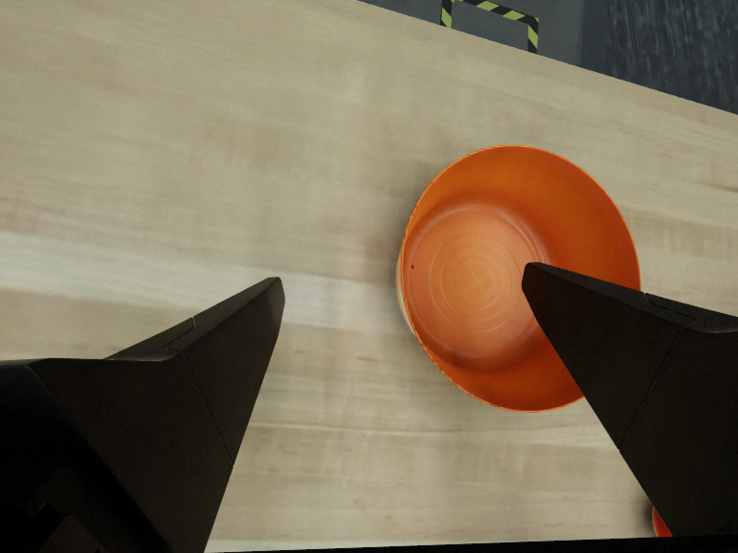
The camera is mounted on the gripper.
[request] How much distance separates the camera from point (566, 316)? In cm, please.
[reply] 8.7
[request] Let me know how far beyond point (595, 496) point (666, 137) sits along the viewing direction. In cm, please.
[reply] 3.8
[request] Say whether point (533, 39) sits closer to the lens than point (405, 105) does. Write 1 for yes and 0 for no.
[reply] 0
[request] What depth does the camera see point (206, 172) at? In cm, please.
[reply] 15.9
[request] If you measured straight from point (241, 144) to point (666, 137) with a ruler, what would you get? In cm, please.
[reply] 29.0
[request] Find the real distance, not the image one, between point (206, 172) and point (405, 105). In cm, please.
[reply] 12.0
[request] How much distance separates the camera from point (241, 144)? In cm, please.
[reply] 16.4
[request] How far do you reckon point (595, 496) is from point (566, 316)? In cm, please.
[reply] 17.2
